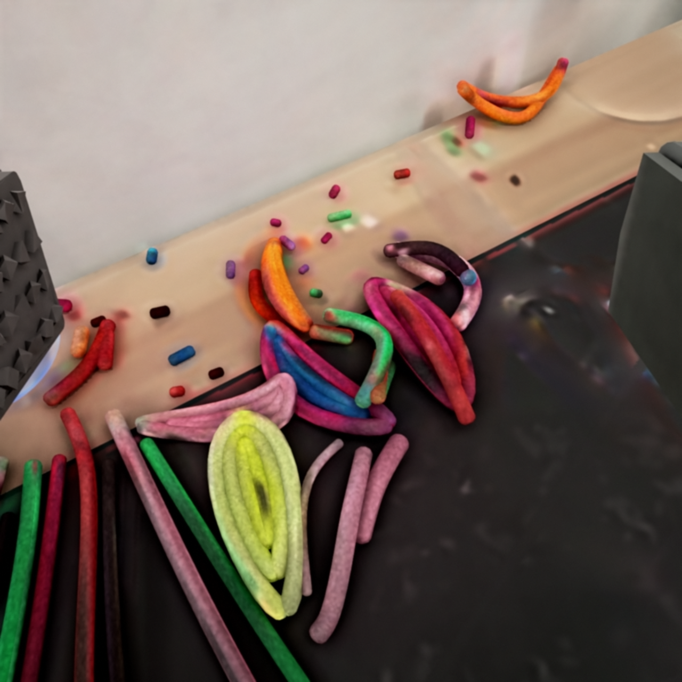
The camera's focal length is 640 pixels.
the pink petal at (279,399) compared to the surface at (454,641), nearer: The surface at (454,641)
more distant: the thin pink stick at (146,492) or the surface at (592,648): The thin pink stick at (146,492)
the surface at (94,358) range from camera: 25.0 cm
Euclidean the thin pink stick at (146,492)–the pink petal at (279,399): 5.4 cm
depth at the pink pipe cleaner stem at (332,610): 18.7 cm
